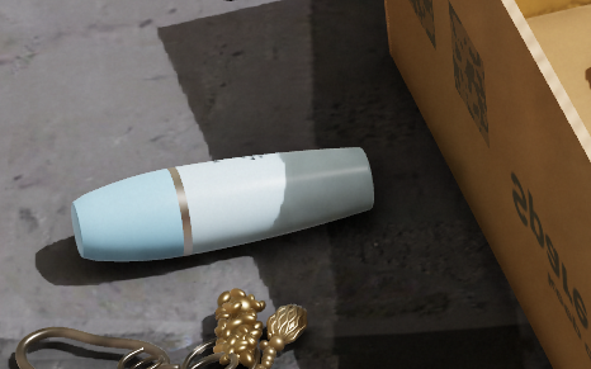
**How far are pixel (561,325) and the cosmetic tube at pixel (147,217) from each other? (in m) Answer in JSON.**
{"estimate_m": 0.132}

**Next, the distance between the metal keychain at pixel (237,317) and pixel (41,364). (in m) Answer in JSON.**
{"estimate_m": 0.059}

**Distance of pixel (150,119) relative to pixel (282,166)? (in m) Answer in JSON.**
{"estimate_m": 0.074}

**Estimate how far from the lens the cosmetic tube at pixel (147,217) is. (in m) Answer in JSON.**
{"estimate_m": 1.010}

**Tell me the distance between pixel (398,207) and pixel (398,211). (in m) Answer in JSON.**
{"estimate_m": 0.002}

